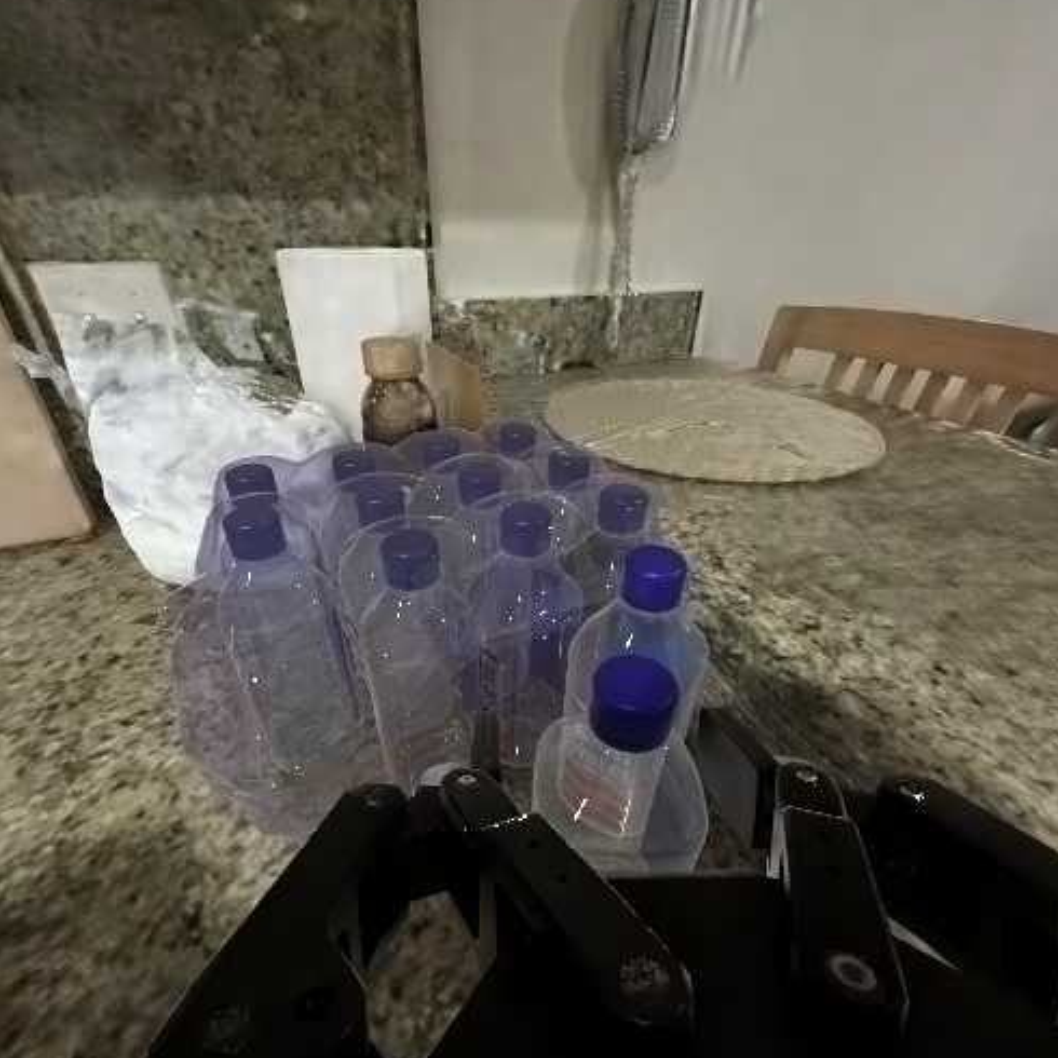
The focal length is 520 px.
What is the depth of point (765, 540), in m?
0.385
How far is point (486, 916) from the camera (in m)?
0.093
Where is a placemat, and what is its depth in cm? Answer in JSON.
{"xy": [717, 426], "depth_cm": 58.4}
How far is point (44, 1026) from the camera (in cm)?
24.1
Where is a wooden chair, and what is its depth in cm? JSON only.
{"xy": [1054, 359], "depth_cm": 59.4}
